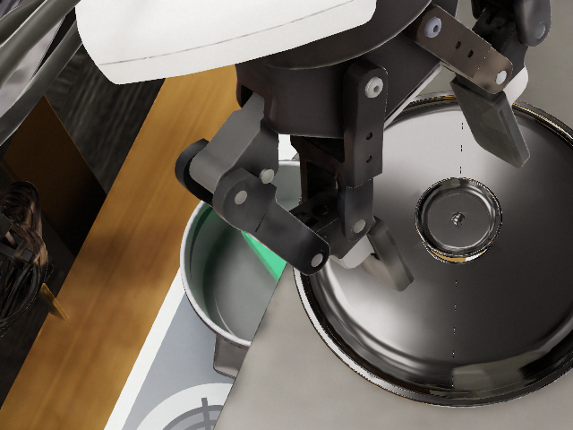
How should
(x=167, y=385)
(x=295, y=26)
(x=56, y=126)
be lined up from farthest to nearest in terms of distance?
(x=56, y=126) > (x=167, y=385) > (x=295, y=26)

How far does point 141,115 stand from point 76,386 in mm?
574

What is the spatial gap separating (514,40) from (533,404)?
0.423 ft

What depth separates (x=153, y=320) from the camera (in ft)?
4.818

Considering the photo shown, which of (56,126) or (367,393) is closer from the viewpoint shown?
(367,393)

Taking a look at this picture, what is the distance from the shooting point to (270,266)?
87.7 cm

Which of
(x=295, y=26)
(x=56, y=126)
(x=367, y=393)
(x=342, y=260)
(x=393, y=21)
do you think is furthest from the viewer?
(x=56, y=126)

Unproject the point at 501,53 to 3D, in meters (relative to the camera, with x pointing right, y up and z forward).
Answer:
(0.071, 0.053, 0.451)

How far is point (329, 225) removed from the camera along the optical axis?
1.422 feet

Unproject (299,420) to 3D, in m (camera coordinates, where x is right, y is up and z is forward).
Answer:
(0.005, -0.074, 0.491)

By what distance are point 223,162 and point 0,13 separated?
2.578ft

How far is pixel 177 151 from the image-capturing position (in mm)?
1539

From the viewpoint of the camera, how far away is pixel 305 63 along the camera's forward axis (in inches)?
14.60

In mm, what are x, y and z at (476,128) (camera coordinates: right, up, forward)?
(67, 31, 486)

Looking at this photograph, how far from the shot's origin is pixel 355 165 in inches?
16.38

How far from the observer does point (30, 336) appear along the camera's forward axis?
1823mm

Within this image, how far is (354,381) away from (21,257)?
702 mm

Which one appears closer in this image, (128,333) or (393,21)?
(393,21)

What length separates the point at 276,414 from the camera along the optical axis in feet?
1.618

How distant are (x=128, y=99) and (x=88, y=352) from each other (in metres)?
0.566

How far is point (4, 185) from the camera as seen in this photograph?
1.398m

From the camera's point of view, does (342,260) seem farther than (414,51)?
Yes
